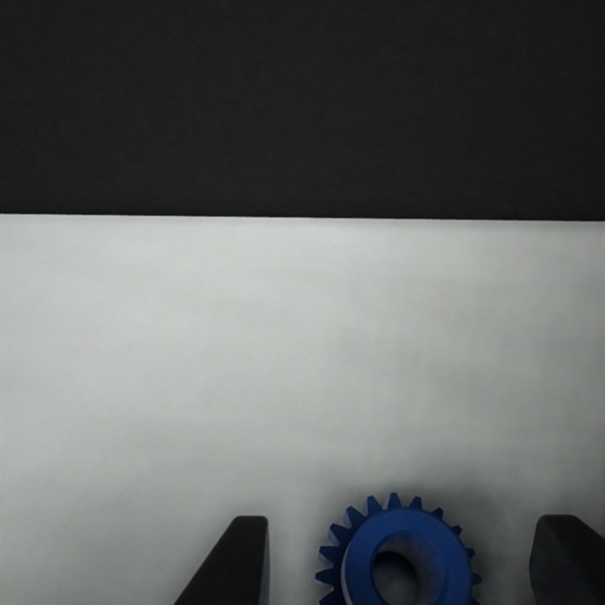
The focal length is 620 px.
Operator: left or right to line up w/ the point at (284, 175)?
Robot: left
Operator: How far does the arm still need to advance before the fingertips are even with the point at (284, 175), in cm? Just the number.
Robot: 7.6
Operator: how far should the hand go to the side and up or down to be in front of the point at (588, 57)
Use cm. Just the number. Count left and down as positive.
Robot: [-5.8, -5.4]
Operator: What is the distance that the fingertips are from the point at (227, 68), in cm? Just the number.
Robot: 11.8
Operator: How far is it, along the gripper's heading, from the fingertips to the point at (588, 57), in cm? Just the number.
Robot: 10.4
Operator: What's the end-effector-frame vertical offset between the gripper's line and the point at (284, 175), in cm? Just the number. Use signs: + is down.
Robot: -3.1
